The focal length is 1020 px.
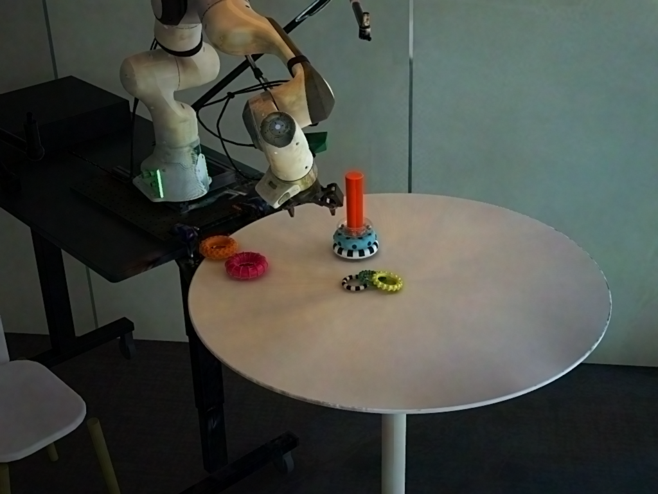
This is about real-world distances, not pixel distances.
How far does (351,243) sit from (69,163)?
109.0cm

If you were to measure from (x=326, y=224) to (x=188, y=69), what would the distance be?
508 mm

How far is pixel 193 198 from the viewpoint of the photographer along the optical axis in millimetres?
2654

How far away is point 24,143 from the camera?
2137 millimetres

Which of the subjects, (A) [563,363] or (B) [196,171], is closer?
(A) [563,363]

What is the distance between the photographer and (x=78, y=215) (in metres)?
2.691

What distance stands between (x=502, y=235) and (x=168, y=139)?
0.867 m

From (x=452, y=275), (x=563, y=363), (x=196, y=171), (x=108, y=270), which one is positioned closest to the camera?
(x=563, y=363)

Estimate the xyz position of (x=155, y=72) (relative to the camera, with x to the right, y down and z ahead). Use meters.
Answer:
(-0.420, -0.423, 2.478)

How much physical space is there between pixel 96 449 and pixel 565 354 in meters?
1.501

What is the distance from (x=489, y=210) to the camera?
2551 mm

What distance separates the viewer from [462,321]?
6.909ft

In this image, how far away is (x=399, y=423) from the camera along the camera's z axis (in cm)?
240.1

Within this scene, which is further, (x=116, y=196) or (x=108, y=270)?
(x=116, y=196)

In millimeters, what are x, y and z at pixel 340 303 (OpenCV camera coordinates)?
(25, 121, 2178)

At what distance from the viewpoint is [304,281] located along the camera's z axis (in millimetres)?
2266

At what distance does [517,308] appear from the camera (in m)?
2.144
